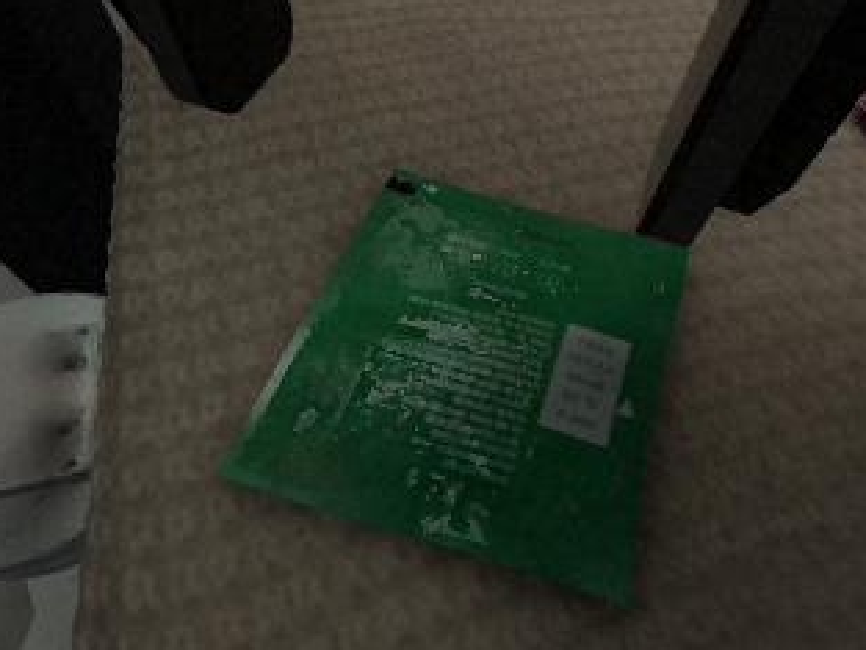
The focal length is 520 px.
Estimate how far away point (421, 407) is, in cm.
11.5
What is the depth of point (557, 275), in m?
0.134
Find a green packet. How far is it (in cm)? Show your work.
Position in the image: (405, 355)
Edge pixels: (304, 317), (650, 425)
Apparent size = √((650 - 304)² + (425 - 317)²) = 362 px
Physical size ≈ 8.3 cm
Depth = focal length · physical size / apparent size = 520 · 8.3 / 362 = 11.9 cm
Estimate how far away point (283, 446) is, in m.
0.110
